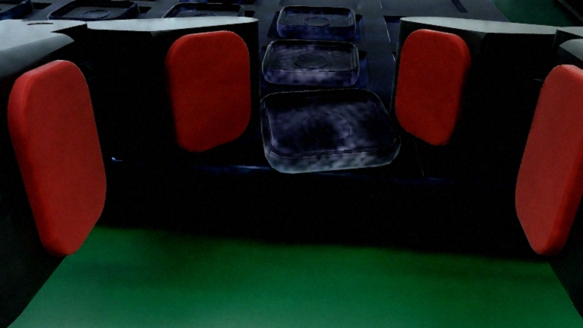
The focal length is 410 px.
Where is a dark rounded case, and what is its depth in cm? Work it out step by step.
Pixel: (337, 61)
Edge pixels: (262, 61), (358, 65)
Span in the image = sqrt((358 - 262)^2 + (65 - 61)^2) = 96 px
Physical span: about 4.8 cm
Distance = focal length * physical span / span in the image = 410 * 4.8 / 96 = 20.5 cm
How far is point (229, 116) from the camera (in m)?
0.130
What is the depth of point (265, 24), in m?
0.261
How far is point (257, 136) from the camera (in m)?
0.168
